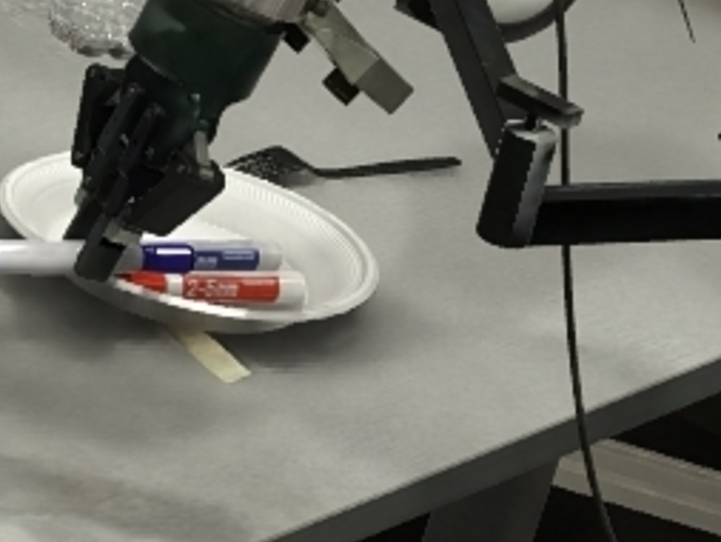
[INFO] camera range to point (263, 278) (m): 4.25
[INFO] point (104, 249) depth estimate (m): 4.09
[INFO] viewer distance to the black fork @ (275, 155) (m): 4.44
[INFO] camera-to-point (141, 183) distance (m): 4.07
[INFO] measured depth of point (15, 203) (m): 4.25
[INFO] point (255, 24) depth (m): 4.05
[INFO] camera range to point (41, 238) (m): 4.20
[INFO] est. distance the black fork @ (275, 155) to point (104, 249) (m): 0.37
